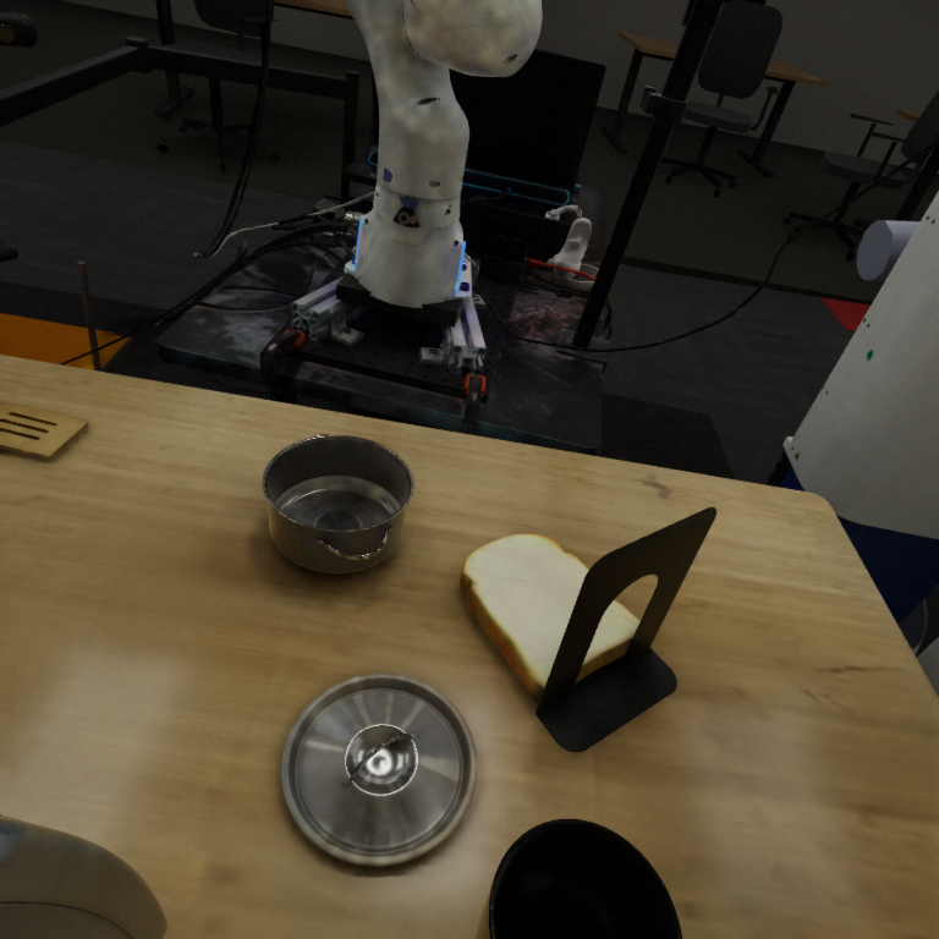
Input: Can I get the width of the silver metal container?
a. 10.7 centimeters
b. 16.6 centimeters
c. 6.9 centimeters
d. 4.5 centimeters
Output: a.
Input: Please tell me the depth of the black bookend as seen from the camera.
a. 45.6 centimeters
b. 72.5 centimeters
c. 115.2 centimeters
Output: a.
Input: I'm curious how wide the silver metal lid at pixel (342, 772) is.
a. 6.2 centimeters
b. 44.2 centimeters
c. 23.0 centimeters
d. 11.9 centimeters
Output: d.
